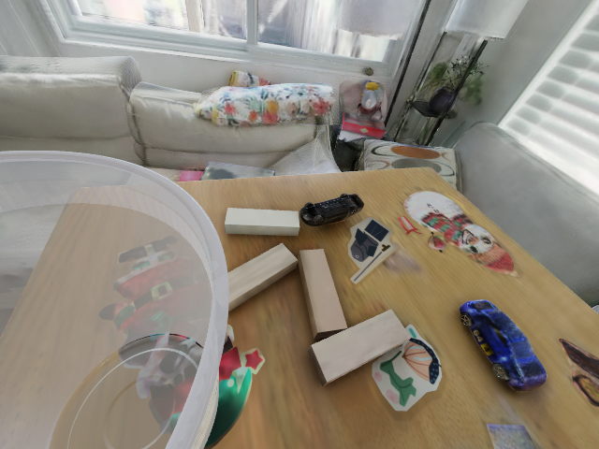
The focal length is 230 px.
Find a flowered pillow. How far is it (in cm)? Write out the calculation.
Position in the image: (290, 109)
Edges: (197, 103), (338, 103)
Size in pixels = 338 − 197 = 141 px
Actual size ≈ 71.2 cm
Depth = focal length × actual size ÷ size in pixels = 230 × 71.2 ÷ 141 = 116.1 cm
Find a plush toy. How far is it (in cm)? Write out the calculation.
Position in the image: (370, 96)
Edges: (369, 82), (369, 121)
Size in pixels = 121 − 82 = 39 px
Actual size ≈ 21.8 cm
Depth = focal length × actual size ÷ size in pixels = 230 × 21.8 ÷ 39 = 128.6 cm
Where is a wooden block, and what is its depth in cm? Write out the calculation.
Position in the image: (283, 263)
Edges: (247, 261), (264, 288)
Size in pixels = √((264 − 247)² + (288 − 261)²) = 32 px
Actual size ≈ 2.7 cm
Depth = focal length × actual size ÷ size in pixels = 230 × 2.7 ÷ 32 = 19.4 cm
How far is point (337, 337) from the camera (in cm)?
17.2
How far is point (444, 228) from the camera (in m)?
0.298
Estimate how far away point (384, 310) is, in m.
0.209
